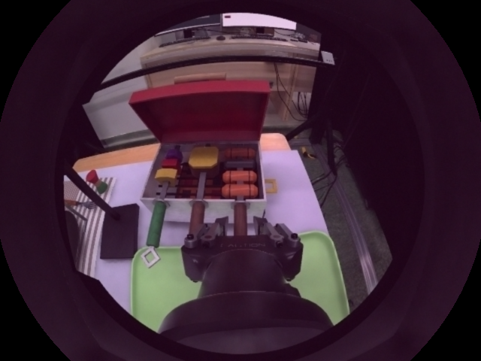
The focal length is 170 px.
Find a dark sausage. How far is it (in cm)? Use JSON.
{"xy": [240, 163], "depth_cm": 28.2}
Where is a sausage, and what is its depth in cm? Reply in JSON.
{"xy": [231, 189], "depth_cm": 25.0}
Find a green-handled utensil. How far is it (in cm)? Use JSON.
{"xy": [152, 241], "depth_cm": 20.0}
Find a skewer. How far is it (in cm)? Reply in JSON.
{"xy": [238, 219], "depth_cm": 22.3}
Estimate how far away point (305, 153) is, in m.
1.321
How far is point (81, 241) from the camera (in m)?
0.262
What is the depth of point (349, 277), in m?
0.734
